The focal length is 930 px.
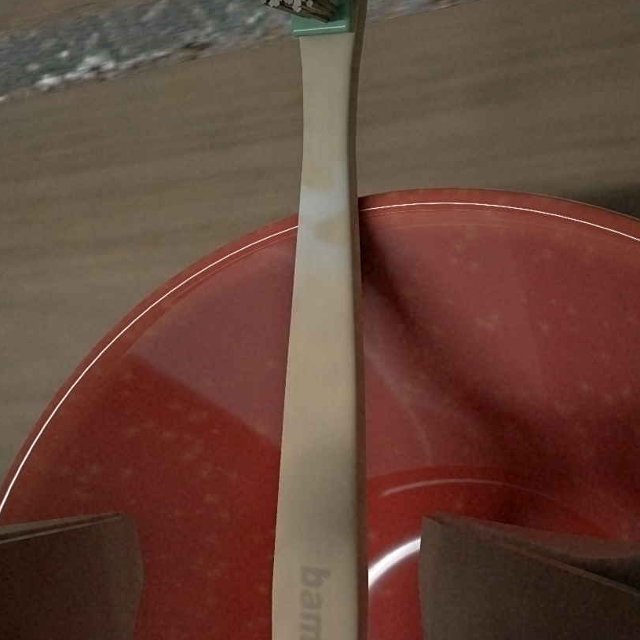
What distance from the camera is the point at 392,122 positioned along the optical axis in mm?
203

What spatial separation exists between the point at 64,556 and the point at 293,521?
2.37 inches

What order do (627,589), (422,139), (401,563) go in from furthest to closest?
(422,139) → (401,563) → (627,589)

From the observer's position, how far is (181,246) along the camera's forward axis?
223mm

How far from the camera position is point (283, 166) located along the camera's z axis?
0.214m

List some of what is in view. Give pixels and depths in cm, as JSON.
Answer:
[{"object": "wooden brush", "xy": [323, 432], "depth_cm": 13.9}]

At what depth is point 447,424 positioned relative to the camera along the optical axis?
0.166 meters

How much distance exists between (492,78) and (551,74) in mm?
12

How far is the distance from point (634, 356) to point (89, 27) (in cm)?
18.0

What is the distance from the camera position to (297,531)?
14.1cm

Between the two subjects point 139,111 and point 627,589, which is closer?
point 627,589

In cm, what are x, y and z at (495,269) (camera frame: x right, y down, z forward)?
(2.6, -0.8, 13.8)

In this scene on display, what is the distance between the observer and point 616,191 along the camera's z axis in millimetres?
177

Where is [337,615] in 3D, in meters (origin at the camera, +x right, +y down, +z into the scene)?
(0.003, 0.044, 0.139)

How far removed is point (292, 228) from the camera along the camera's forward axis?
14.6cm

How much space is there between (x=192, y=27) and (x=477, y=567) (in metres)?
0.188

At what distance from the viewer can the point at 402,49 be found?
0.205 meters

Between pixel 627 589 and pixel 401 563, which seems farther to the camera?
pixel 401 563
